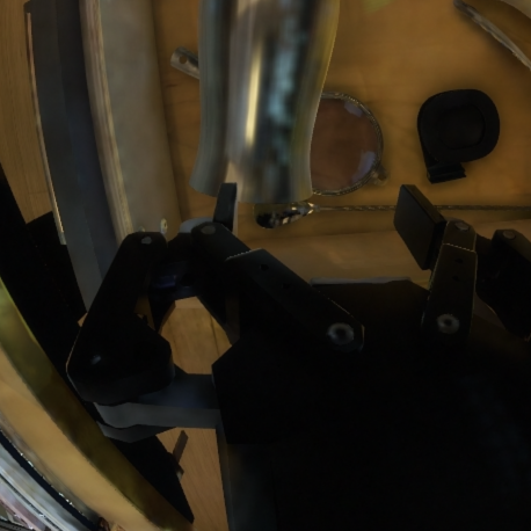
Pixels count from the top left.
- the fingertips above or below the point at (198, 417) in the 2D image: above
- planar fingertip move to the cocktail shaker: left: 1.2 centimetres; up: 5.6 centimetres
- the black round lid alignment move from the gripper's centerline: right: 11.6 centimetres; up: 0.3 centimetres
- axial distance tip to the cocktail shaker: 4.4 centimetres
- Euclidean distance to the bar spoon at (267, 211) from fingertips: 11.6 centimetres
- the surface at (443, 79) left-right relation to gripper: right
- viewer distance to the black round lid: 24.5 centimetres
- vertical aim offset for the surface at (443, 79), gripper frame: up: 4.2 centimetres
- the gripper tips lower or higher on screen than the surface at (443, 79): lower
